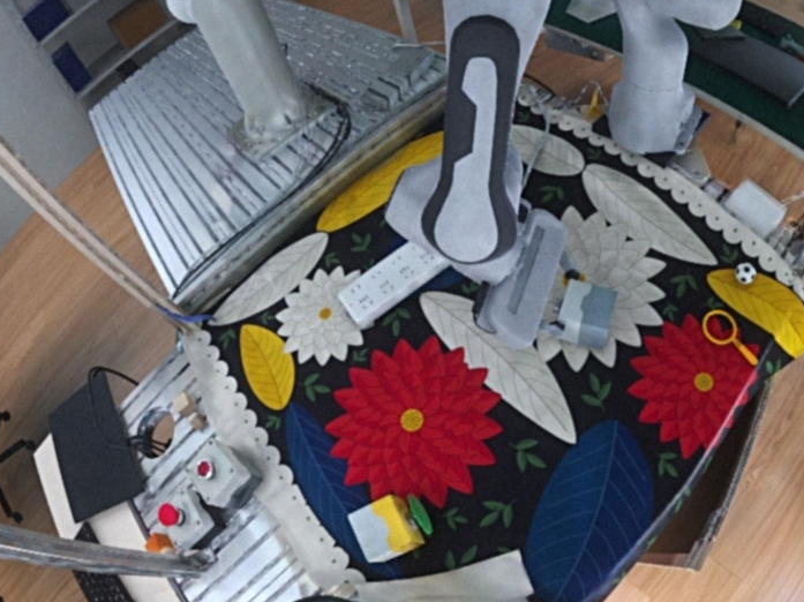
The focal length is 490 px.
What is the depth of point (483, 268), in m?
0.612
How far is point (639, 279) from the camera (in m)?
0.760
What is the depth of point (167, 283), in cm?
81.3
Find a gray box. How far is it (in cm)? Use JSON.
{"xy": [588, 310], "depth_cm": 66.8}
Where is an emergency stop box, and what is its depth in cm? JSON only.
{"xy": [185, 512], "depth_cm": 59.6}
